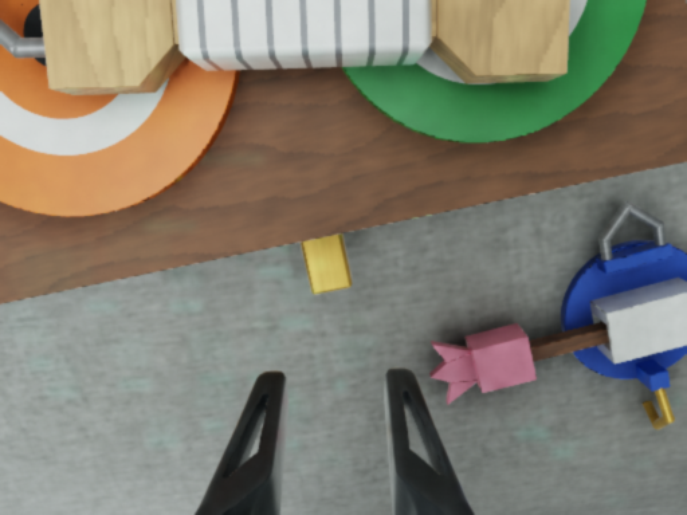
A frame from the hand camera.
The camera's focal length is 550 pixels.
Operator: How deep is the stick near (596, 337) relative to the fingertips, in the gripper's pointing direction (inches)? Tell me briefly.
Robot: Roughly 1.8 inches ahead of the tips.
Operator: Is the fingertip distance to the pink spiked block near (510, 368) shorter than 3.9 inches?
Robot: Yes
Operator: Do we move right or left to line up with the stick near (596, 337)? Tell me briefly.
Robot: Right, judging by the image.
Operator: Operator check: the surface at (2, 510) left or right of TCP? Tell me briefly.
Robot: left
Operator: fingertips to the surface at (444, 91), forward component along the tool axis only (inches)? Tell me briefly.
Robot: Approx. 0.7 inches.
